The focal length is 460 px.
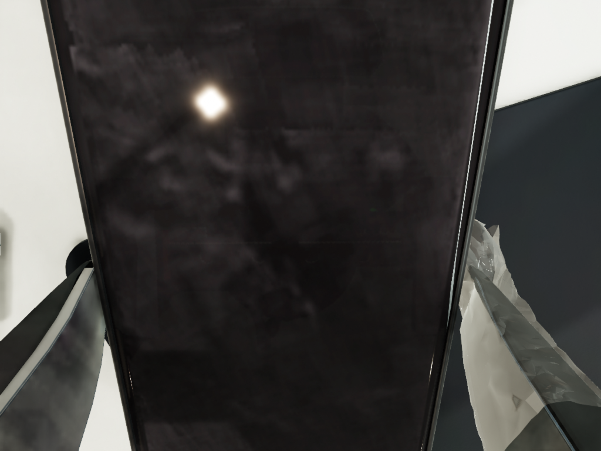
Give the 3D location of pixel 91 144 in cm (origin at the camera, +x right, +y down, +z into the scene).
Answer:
(-4.0, -1.6, 8.7)

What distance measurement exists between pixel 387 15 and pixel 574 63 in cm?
7.8

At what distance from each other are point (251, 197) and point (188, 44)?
0.030 metres

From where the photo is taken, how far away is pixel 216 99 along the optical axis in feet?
0.276

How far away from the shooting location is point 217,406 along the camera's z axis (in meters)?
0.116

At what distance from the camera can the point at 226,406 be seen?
0.380ft

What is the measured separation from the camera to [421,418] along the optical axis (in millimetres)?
118

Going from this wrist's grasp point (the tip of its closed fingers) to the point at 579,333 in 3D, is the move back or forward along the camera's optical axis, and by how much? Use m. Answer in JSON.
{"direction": "forward", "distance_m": 0.056}

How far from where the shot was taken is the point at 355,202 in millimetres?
93

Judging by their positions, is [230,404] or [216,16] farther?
[230,404]

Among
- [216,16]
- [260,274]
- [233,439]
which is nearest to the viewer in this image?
[216,16]

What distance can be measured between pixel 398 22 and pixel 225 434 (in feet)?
0.346

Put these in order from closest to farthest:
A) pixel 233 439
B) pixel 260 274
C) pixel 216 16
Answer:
pixel 216 16
pixel 260 274
pixel 233 439

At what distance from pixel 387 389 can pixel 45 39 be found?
0.130 m

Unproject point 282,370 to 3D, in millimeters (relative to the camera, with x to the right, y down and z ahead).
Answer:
(-4, 35, 111)

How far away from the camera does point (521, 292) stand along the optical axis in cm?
15.5

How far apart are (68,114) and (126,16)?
0.83 inches

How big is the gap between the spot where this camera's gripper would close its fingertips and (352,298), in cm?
1.7

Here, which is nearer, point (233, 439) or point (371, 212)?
point (371, 212)

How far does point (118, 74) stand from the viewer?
0.269ft

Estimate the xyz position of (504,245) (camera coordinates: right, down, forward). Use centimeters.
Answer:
(6.6, 0.7, 14.8)

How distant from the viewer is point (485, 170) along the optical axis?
13.7cm

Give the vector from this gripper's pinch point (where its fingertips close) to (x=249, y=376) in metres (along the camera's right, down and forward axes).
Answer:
(-0.008, 0.023, 0.004)

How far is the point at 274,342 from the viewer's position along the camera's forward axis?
107 mm

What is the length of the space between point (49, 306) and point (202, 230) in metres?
0.034

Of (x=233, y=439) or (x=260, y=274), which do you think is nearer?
(x=260, y=274)

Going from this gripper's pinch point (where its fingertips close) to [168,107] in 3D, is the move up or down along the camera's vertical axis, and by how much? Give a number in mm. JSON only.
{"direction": "up", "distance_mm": 35}
